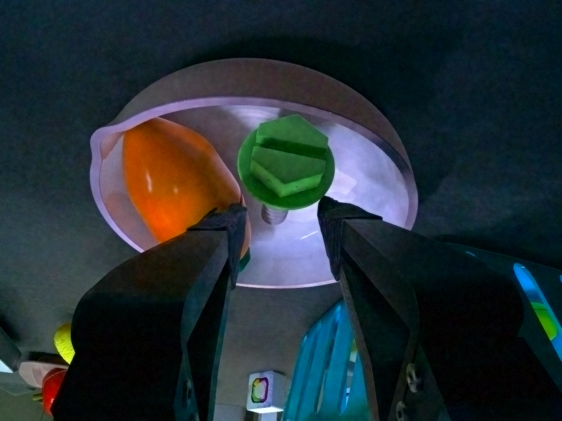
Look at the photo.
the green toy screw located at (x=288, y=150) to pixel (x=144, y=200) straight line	5.1 centimetres
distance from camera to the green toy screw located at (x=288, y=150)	13.5 centimetres
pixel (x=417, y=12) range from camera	11.6 centimetres
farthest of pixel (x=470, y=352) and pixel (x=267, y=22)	Pixel (x=267, y=22)
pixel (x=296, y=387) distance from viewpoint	28.2 centimetres
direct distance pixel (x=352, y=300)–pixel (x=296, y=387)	19.1 centimetres
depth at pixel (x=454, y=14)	11.5 centimetres
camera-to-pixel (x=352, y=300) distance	11.8 centimetres
